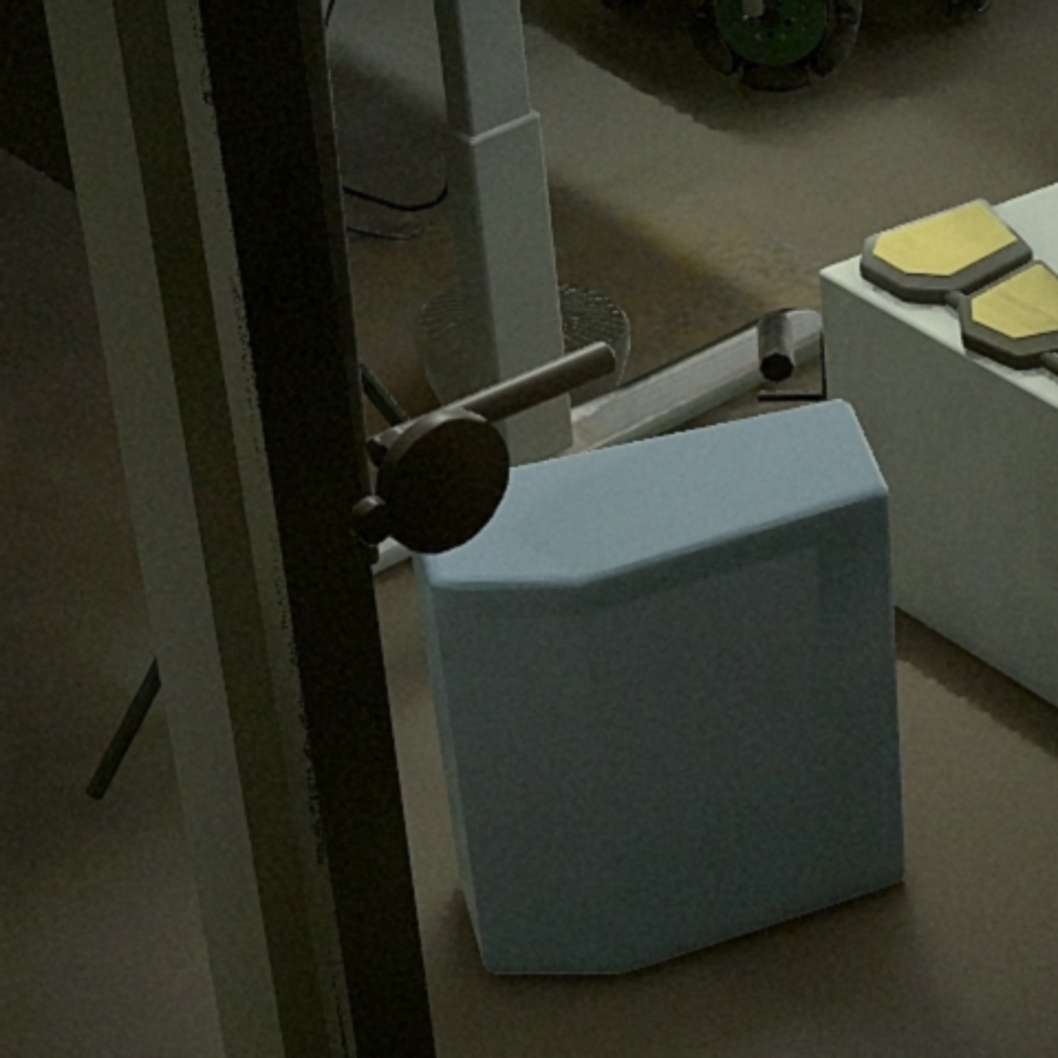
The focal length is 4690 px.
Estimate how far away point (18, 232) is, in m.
4.913
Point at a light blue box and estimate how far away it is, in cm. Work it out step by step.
Location: (728, 598)
Edges: (637, 441), (711, 945)
Span in pixels = sqrt((711 - 637)^2 + (945 - 441)^2) = 509 px
Real span: about 42.0 cm
Depth = focal length * real span / span in pixels = 4690 * 42.0 / 509 = 387.0 cm
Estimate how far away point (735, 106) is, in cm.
502.7
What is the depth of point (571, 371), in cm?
274.3
